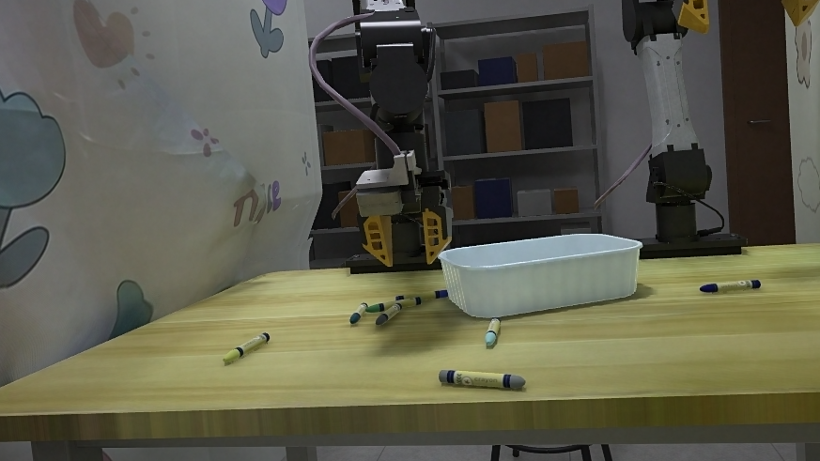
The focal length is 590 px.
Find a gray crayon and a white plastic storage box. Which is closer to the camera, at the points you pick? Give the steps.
Gray crayon: pixel (497, 378), depth ≈ 46.3 cm
White plastic storage box: pixel (539, 280), depth ≈ 67.5 cm
Compare the depths: 46.3 < 67.5
Closer to the camera: gray crayon
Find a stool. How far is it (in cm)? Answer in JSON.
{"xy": [586, 458], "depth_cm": 146.8}
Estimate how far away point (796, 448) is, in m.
0.953
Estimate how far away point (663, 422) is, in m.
0.428
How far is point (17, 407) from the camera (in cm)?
50.5
